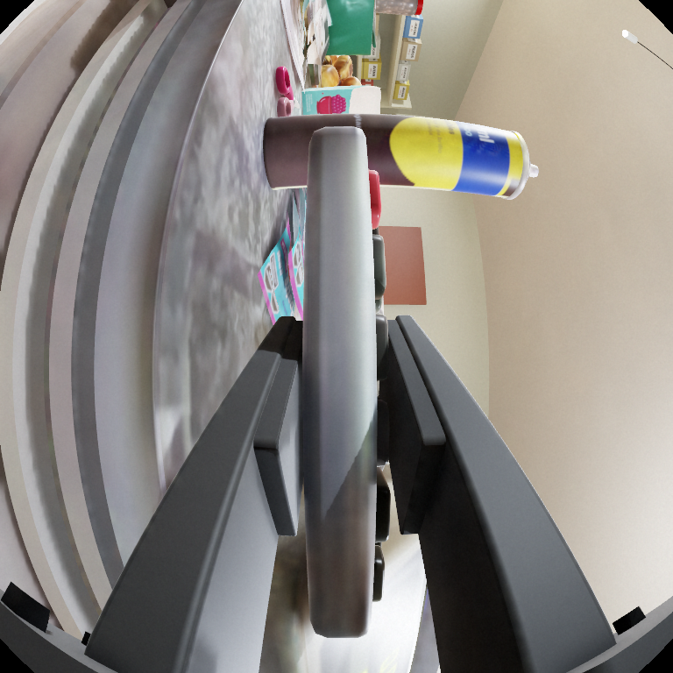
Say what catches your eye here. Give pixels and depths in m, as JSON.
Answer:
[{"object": "pink scissors", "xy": [280, 74], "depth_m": 0.197}, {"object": "long grey slab", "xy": [350, 415], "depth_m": 0.050}]

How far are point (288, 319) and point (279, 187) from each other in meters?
0.194

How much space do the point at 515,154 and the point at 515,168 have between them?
0.011m

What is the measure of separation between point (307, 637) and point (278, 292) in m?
0.234

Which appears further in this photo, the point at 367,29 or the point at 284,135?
the point at 367,29

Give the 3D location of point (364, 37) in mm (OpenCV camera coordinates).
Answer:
(60, -631, 439)

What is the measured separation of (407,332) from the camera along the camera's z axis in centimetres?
6.2

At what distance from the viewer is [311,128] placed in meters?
0.185

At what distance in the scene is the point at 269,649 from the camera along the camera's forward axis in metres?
0.072

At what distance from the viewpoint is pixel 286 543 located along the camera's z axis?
0.106 metres

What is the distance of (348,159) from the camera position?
57 mm

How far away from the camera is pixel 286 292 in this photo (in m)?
0.268

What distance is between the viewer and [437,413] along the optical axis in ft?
0.126

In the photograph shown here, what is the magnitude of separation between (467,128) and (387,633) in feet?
1.082

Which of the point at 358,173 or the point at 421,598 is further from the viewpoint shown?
the point at 421,598

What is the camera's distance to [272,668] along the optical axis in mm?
70

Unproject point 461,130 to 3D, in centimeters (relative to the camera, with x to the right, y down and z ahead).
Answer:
(9.3, -15.3, 18.3)

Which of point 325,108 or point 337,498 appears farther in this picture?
point 325,108
